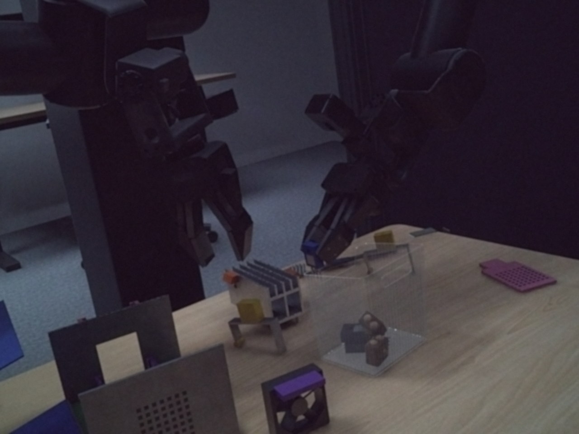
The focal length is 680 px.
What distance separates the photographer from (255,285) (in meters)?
0.84

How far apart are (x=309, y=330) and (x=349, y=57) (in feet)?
4.50

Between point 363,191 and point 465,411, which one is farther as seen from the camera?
point 363,191

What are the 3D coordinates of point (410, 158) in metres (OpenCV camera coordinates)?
(0.171, -0.083, 0.953)

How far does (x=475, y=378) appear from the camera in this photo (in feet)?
2.24

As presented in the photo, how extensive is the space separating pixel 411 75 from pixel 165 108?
0.40m

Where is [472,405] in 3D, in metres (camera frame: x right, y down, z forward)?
(0.173, 0.178, 0.638)

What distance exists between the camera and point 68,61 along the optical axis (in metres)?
0.69

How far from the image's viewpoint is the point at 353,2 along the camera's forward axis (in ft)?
6.62

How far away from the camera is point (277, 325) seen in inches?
31.02

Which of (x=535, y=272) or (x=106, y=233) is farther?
(x=106, y=233)

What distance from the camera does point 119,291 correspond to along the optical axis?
109.9cm

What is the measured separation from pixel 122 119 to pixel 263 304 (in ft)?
1.32

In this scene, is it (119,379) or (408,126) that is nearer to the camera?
(119,379)

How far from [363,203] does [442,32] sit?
0.892 ft

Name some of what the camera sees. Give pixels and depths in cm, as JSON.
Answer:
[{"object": "heatsink", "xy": [274, 284], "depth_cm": 83.0}, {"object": "fan", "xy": [288, 384], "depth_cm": 60.8}, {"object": "blue transistor", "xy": [314, 259], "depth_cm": 87.9}, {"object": "pink perforated panel", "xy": [516, 280], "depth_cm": 88.3}, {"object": "clear plastic container", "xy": [386, 280], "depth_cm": 79.4}, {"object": "clip", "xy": [254, 309], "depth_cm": 78.7}]

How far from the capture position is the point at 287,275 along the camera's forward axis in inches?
33.95

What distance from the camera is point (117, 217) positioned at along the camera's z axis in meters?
1.07
